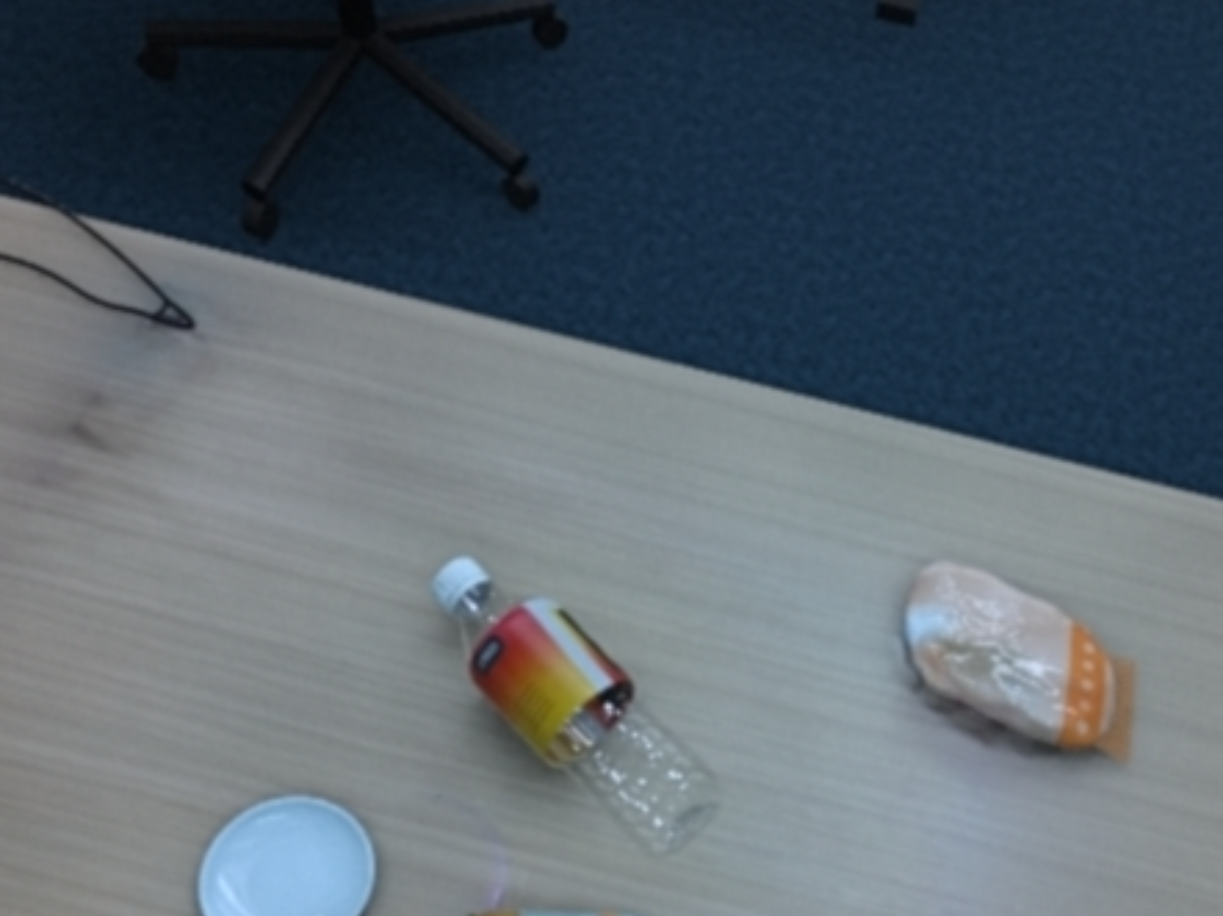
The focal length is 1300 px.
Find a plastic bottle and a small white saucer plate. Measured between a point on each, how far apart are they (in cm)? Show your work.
Plastic bottle: at (593, 729), depth ≈ 70.8 cm
Small white saucer plate: at (311, 864), depth ≈ 71.1 cm
Difference across the image ≈ 17.1 cm
Depth difference = 71.1 − 70.8 = 0.3 cm
Straight-line distance = √(difference across the image² + depth difference²) = √(17.1² + 0.3²) = 17.1 cm
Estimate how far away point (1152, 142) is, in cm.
215.8
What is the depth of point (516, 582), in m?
0.816
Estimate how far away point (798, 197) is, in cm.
200.2
